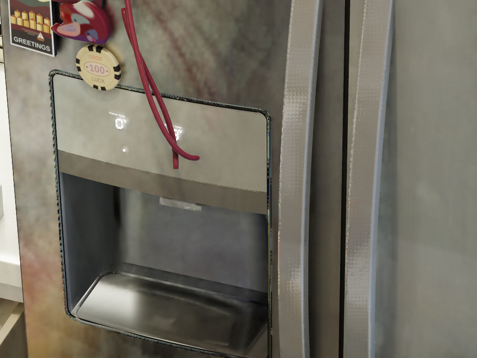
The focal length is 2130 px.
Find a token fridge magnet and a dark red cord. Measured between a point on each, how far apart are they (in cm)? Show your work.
Token fridge magnet: at (98, 68), depth: about 258.9 cm
Dark red cord: at (127, 20), depth: about 251.6 cm
Gap across the image: about 6.6 cm
Depth gap = 258.9 - 251.6 = 7.3 cm
Total distance = sqrt(gap across the image^2 + depth gap^2) = sqrt(6.6^2 + 7.3^2) = 9.8 cm
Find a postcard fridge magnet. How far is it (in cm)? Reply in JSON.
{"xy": [27, 2], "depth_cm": 259.0}
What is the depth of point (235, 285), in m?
2.888
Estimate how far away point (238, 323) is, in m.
2.818
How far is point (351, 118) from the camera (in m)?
2.517
